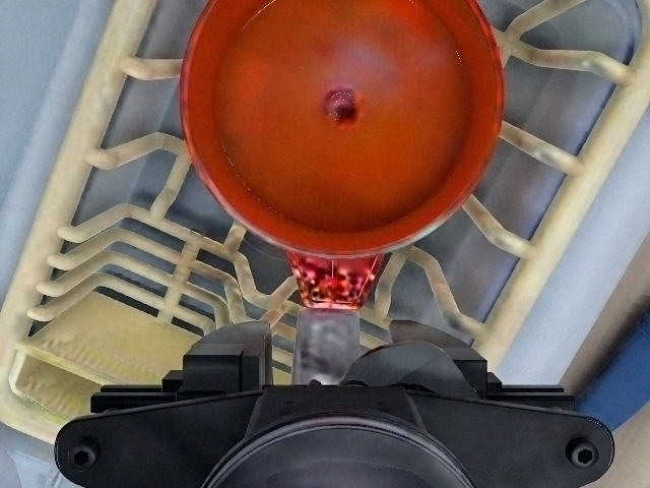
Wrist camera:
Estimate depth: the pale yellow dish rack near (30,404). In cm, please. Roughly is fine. roughly 21 cm
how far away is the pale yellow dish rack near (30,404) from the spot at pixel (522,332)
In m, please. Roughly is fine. roughly 0.14 m
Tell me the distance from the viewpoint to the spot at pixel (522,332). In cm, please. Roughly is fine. roughly 21 cm
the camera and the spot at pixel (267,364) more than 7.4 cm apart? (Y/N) Y
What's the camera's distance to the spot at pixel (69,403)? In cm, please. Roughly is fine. roughly 22 cm
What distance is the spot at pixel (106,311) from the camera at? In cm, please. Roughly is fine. roughly 23 cm
